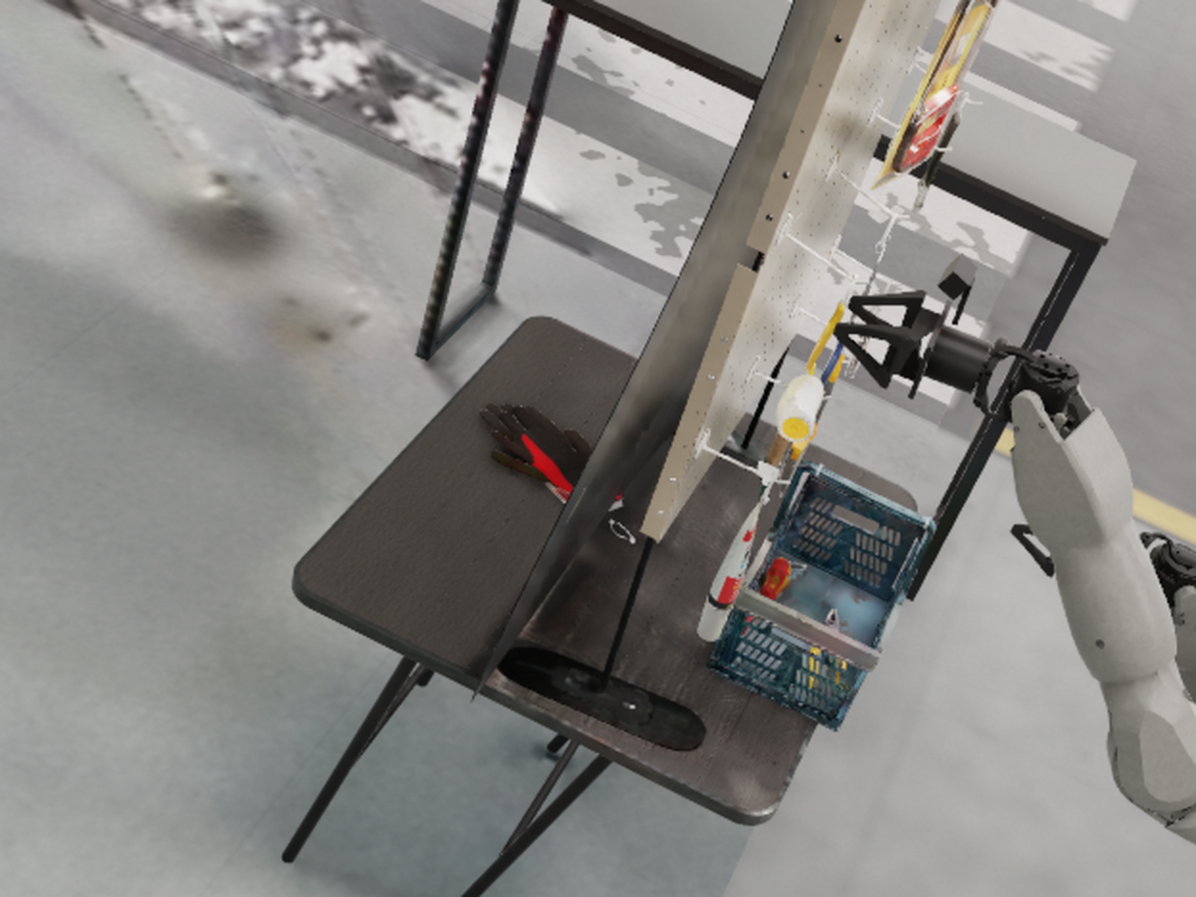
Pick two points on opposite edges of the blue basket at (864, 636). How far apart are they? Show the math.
Actual span ≈ 30.1 cm
Edges: (771, 700), (873, 493)
Span in the image = √((873 − 771)² + (700 − 493)²) = 231 px
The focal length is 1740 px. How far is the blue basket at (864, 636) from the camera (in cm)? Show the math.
Depth = focal length × actual span / span in the image = 1740 × 30.1 / 231 = 226.7 cm
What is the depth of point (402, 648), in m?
2.153
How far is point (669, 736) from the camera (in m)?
2.167
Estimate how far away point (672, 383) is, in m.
2.293
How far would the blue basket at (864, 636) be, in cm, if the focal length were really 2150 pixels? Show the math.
Depth = focal length × actual span / span in the image = 2150 × 30.1 / 231 = 280.2 cm
